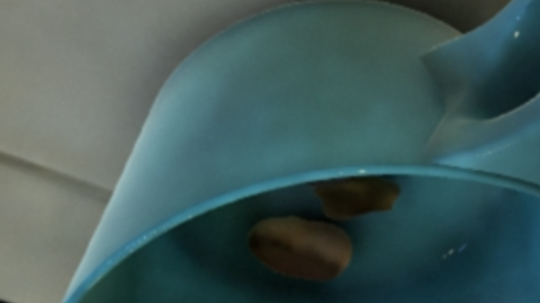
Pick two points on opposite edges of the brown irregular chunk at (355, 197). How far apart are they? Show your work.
Physical span ≈ 1.4 cm
Edges: (322, 204), (399, 188)
Span in pixels = √((399 - 322)² + (204 - 188)²) = 79 px
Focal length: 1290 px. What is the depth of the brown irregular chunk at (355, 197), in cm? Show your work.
Distance = focal length × physical span / span in pixels = 1290 × 1.4 / 79 = 22.9 cm
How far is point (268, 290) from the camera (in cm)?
25.4
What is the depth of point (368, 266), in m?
0.251
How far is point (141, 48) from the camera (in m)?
0.226
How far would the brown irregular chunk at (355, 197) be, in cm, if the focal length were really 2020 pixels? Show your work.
Distance = focal length × physical span / span in pixels = 2020 × 1.4 / 79 = 35.8 cm
